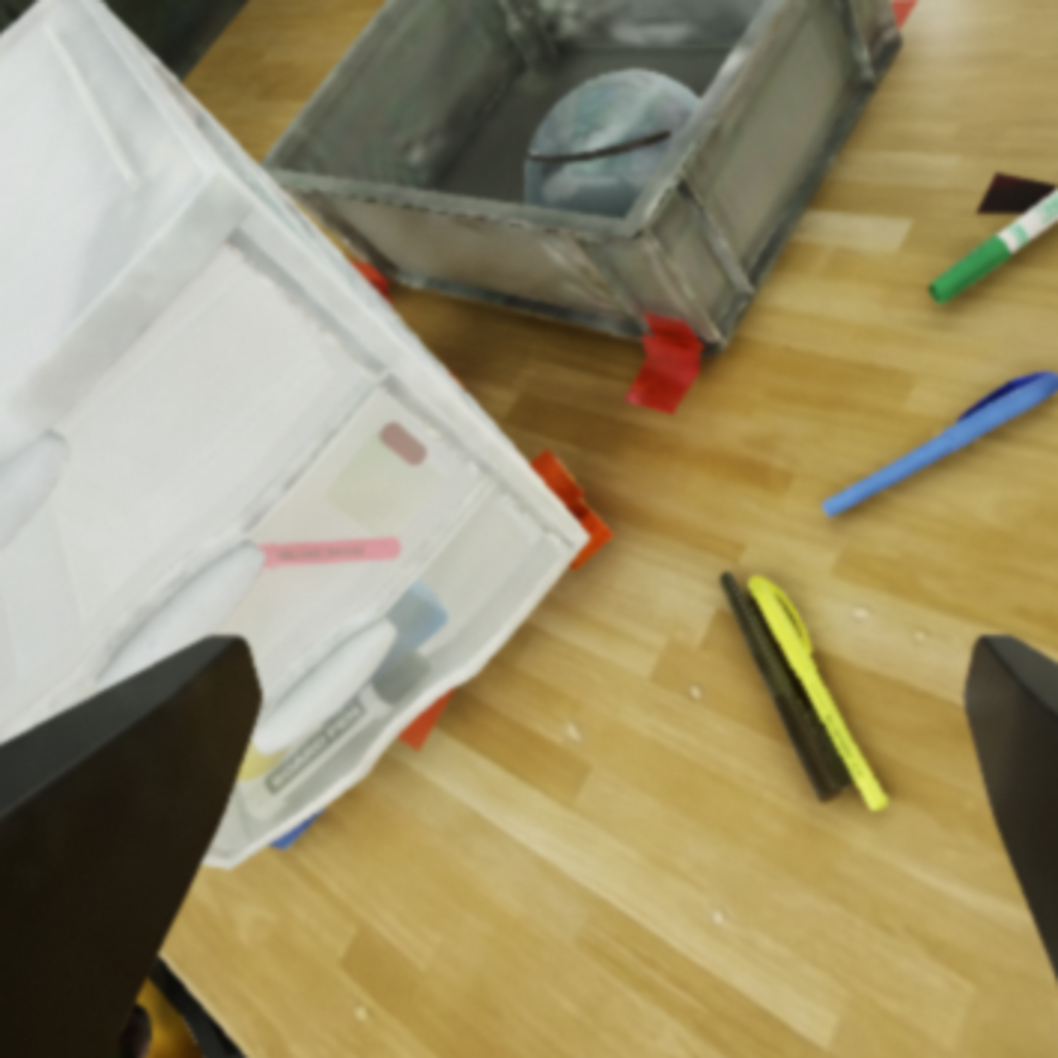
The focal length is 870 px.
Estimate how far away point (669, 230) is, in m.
0.50
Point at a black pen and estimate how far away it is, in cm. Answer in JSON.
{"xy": [818, 767], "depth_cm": 41.1}
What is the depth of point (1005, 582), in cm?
42.8
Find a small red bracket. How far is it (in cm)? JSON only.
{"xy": [660, 394], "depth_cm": 57.1}
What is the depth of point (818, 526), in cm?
48.4
